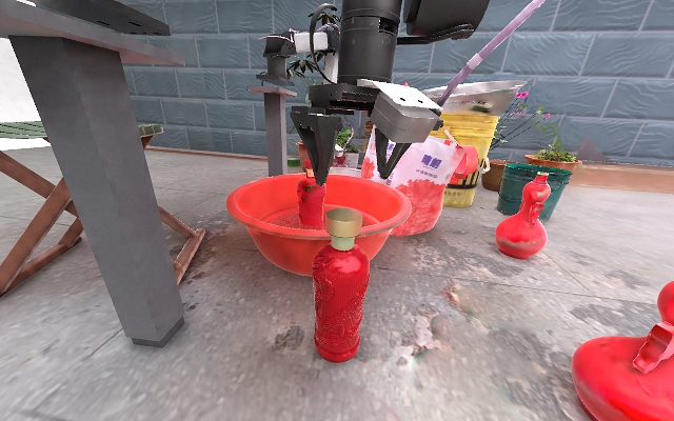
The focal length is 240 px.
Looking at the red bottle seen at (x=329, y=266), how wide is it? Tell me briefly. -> I'd estimate 2.8 inches.
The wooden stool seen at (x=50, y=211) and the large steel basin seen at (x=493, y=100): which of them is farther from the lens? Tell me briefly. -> The large steel basin is deeper.
